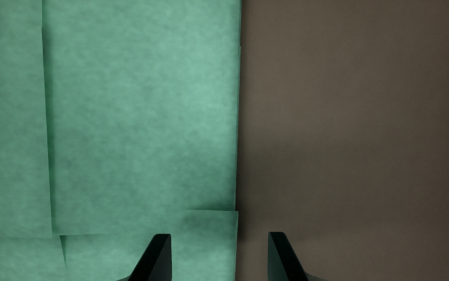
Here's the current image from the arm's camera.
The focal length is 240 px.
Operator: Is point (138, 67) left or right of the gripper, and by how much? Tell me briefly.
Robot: About 0.033m to the left.
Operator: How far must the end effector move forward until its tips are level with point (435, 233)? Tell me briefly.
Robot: 0.017m from the fingertips.
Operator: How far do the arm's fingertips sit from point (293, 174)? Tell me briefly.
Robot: 0.048m in a straight line.
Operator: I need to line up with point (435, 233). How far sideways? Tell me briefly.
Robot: Close to 0.103m to the right.
